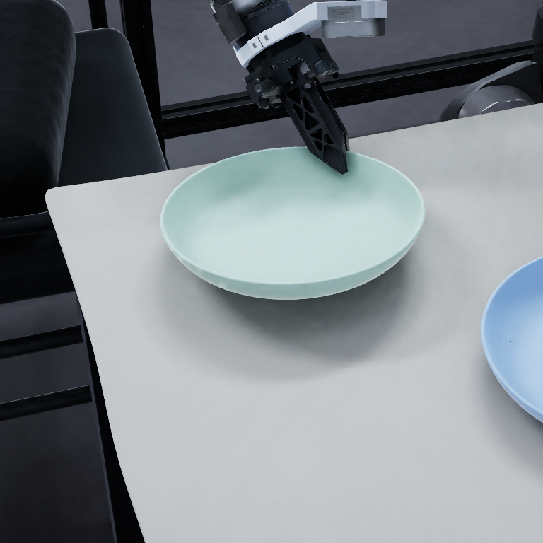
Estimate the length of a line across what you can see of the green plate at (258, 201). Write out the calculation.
True size ≈ 19.3 cm
Edges: (159, 223), (423, 223)
Size in pixels = 423 − 159 = 264 px
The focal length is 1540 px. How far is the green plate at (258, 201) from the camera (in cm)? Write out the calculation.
Distance = focal length × true size / size in pixels = 1540 × 19.3 / 264 = 112.6 cm
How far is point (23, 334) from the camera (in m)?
2.264
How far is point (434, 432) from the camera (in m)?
1.005
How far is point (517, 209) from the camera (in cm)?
118.1
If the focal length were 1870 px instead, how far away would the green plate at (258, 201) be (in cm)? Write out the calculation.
Distance = focal length × true size / size in pixels = 1870 × 19.3 / 264 = 136.7 cm
